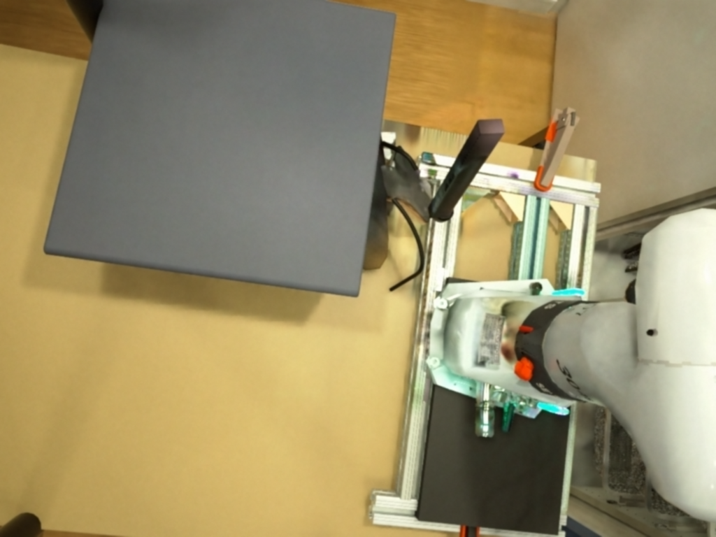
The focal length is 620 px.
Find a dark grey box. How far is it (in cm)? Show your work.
Position in the image: (286, 108)
Endpoints: (76, 112), (378, 154)
Span in the image = √((378 - 76)² + (154 - 112)²) = 305 px
Physical span ≈ 33.5 cm
Distance from the camera = focal length · physical span / span in the image = 620 · 33.5 / 305 = 68.1 cm
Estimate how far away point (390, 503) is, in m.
0.818
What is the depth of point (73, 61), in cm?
83.8
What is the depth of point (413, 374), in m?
0.847
